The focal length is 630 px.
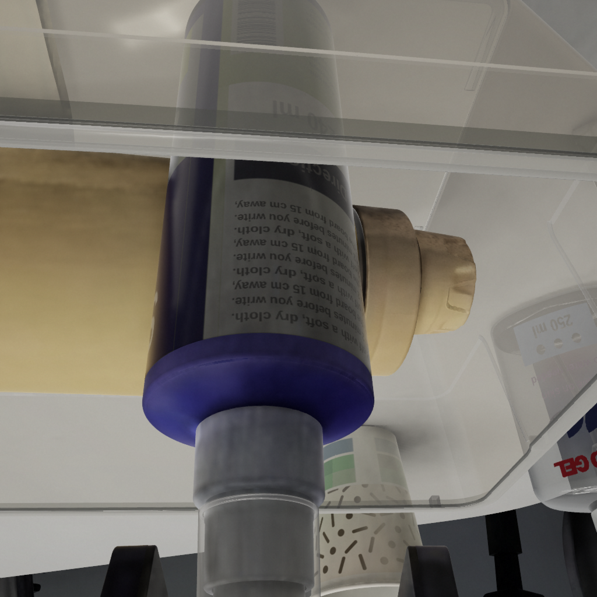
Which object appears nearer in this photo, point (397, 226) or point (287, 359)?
point (287, 359)

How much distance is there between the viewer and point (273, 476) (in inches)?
4.59

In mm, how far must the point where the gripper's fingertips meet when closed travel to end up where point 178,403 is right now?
37

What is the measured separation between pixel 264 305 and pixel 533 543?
5.457 ft

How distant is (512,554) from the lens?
114.2cm

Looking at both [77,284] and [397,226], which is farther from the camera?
[397,226]

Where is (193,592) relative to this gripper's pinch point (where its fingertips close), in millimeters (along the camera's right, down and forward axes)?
(-279, 743, 1573)

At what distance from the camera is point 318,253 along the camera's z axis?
0.136 meters

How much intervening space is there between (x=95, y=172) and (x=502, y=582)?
1126mm

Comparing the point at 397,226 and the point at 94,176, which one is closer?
the point at 94,176

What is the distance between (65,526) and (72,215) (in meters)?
0.522

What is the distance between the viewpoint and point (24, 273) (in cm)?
19.1

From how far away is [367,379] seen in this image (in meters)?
0.131

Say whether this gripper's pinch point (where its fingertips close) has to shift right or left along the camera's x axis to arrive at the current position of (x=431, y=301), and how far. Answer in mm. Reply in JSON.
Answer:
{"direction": "right", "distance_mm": 53}

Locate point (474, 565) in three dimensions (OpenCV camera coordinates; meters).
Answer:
(0.439, 0.664, 1.558)

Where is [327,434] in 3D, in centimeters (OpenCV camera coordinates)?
(0.6, 3.1, 14.1)

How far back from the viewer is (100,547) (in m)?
0.687

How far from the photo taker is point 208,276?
0.130 m

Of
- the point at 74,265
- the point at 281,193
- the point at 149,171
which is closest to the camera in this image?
the point at 281,193

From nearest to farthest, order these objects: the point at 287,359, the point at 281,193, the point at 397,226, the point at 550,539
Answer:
1. the point at 287,359
2. the point at 281,193
3. the point at 397,226
4. the point at 550,539

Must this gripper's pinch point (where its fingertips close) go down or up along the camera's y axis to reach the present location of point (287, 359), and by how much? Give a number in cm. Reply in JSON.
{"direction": "up", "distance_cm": 3.6}

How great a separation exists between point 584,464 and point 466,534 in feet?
4.745

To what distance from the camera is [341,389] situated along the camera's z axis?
127 millimetres

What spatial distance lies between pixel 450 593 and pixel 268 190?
8.9cm

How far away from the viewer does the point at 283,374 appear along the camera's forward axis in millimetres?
120

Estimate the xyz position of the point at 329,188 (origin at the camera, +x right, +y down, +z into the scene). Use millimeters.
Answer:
(8, -27, 152)

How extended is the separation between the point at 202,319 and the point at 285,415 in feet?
0.083
